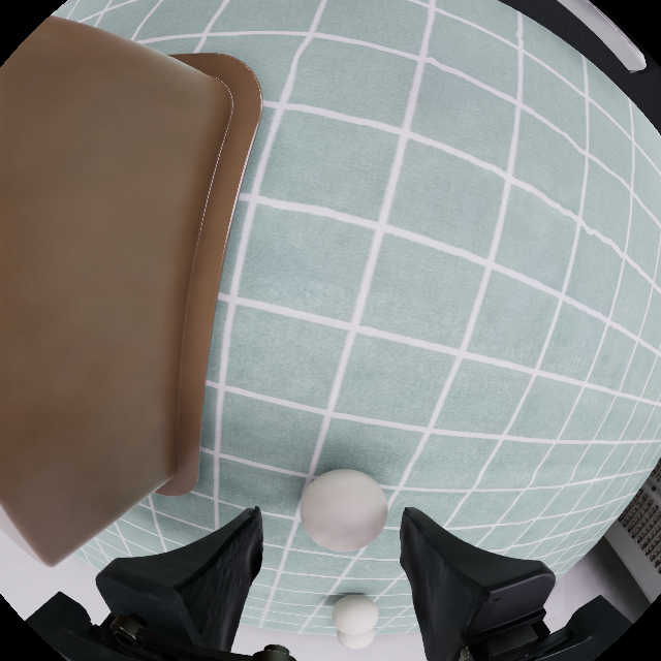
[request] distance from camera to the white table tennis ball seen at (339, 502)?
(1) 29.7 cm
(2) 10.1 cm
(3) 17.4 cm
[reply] 2
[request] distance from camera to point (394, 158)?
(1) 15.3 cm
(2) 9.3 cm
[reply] 2
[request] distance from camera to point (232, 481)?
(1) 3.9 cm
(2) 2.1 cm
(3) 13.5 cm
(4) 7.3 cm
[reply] 3
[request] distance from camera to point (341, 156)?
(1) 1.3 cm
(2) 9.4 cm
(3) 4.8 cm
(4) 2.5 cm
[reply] 2
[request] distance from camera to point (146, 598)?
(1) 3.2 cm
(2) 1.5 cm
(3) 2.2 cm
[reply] 1
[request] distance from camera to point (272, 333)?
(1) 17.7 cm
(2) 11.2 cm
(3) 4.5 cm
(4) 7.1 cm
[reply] 2
